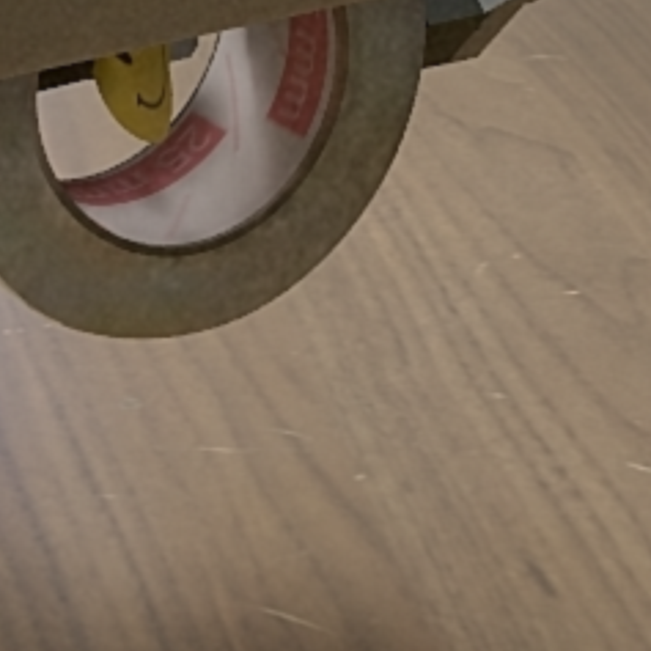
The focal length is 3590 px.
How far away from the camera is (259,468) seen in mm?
690

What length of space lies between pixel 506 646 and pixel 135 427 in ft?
0.368

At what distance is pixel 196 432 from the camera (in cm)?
70.5

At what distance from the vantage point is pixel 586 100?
2.842 ft

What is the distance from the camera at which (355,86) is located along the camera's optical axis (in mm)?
442

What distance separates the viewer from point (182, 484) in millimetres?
684

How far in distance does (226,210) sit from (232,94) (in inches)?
0.78

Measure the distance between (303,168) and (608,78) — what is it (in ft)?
1.461

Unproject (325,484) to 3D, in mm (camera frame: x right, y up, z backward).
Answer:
(0, -30, -684)

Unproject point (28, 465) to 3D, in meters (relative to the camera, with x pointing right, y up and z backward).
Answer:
(-0.057, -0.027, -0.692)

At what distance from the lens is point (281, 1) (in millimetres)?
388

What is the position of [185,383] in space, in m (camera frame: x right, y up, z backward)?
(-0.028, -0.012, -0.725)

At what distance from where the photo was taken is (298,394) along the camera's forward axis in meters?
0.720

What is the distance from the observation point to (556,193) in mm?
813

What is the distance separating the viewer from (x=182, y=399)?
71.8 centimetres
